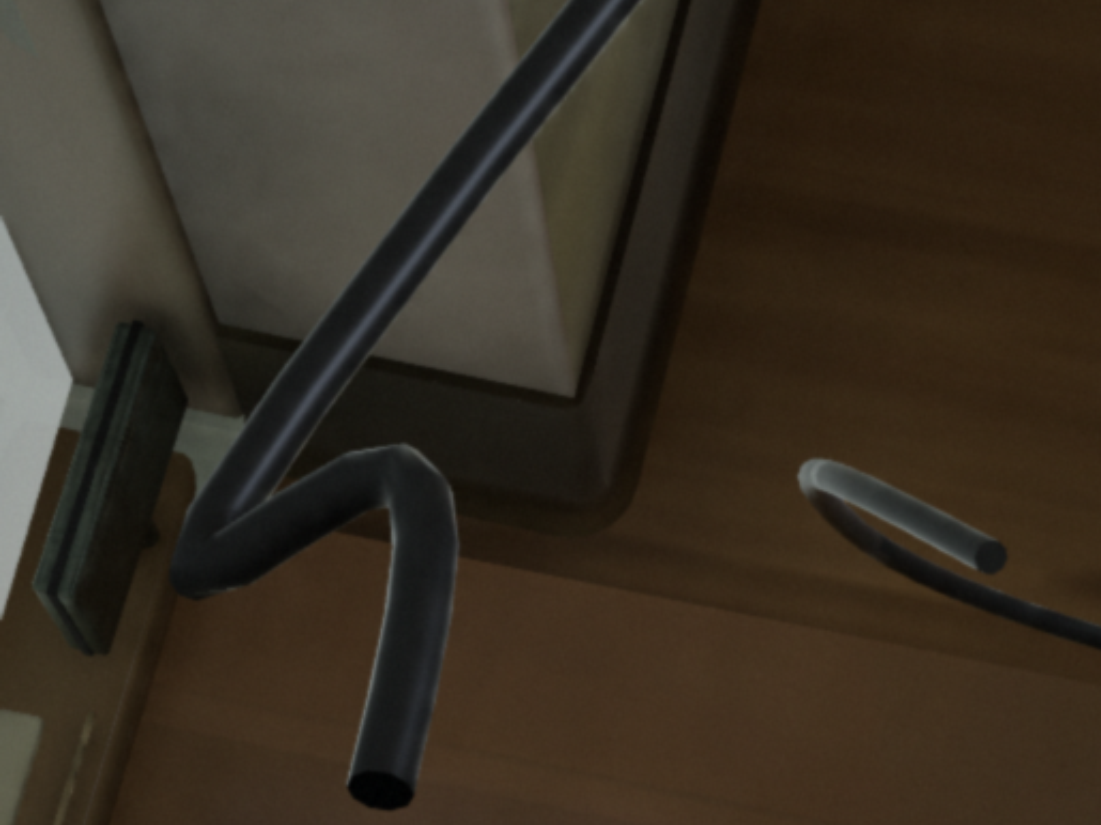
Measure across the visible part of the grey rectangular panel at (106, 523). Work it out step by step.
Physical size ≈ 11.0 cm
Edge pixels: (68, 645), (164, 346)
Size in the image = √((164 - 68)² + (645 - 346)²) = 314 px
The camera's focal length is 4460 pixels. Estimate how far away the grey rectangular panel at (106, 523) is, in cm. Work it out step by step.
Distance = focal length · physical size / size in the image = 4460 · 11.0 / 314 = 156.2 cm
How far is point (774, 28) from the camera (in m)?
1.717
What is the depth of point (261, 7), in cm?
130.2
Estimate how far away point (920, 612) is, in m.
1.630
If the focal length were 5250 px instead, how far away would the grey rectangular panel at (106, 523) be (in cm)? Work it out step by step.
Distance = focal length · physical size / size in the image = 5250 · 11.0 / 314 = 183.9 cm
